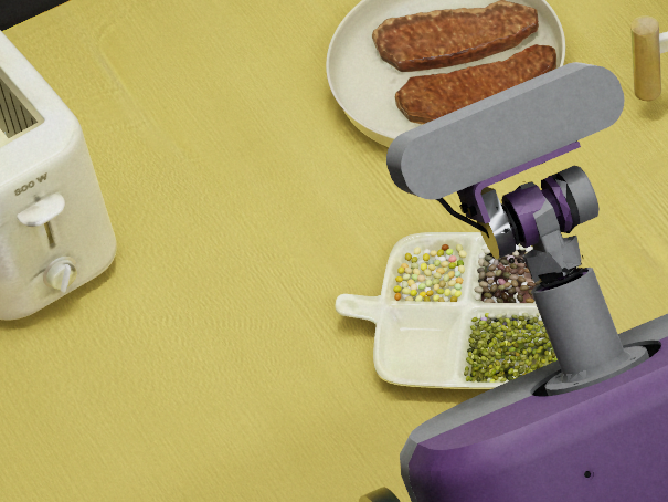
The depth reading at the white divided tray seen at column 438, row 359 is 3.2 metres.
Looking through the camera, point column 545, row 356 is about 3.1 metres away.
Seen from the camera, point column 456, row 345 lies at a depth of 3.2 metres.
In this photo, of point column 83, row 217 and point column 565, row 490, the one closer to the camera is point column 565, row 490.
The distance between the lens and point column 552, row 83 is 2.5 metres.
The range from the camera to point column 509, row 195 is 2.5 metres.
